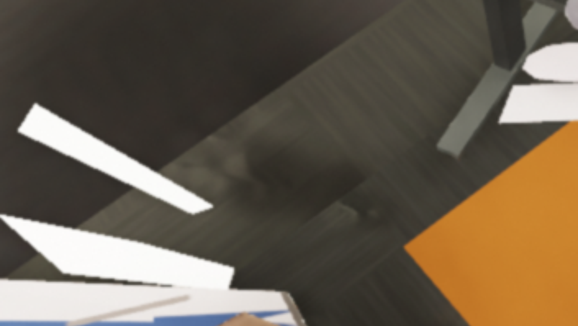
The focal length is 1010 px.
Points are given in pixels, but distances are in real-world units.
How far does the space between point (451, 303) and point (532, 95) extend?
0.845 metres

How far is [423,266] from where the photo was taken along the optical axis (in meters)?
2.380

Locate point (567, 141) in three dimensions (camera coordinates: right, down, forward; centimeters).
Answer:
(68.2, -5.2, 243.3)

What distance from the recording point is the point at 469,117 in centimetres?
246.6

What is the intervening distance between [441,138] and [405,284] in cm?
37.2

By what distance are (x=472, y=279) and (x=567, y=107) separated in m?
0.848

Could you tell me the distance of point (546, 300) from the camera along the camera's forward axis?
225.3cm

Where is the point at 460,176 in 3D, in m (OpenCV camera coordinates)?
(0.426, 0.032, 2.469)

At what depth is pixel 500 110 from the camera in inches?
99.56

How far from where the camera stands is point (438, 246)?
2394 millimetres

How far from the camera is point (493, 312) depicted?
227.5cm

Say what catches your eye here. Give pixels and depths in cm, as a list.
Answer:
- flat white sheet (524, 102): 158.6 cm

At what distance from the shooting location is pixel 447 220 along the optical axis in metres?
2.420

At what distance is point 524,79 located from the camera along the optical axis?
8.377 ft
